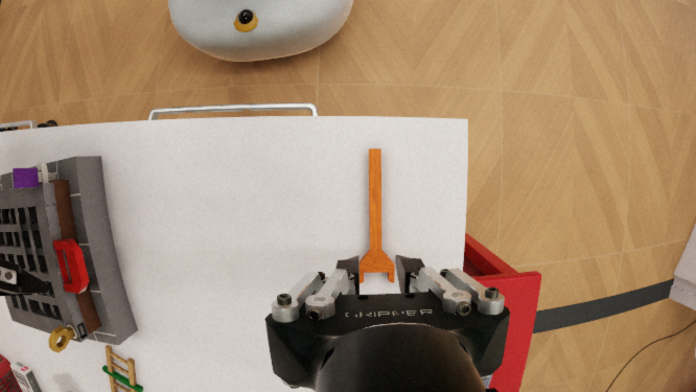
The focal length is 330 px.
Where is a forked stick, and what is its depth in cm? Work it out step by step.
Location: (381, 263)
Edges: (377, 148), (377, 272)
Apparent span = 272 − 148 = 124 px
Actual span ≈ 10.3 cm
Depth = focal length × actual span ÷ apparent span = 330 × 10.3 ÷ 124 = 27.4 cm
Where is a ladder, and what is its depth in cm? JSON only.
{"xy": [132, 370], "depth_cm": 26.2}
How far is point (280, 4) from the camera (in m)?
0.736
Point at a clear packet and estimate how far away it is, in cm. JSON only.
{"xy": [72, 385], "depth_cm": 26.1}
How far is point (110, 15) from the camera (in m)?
0.975
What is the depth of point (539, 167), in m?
1.048
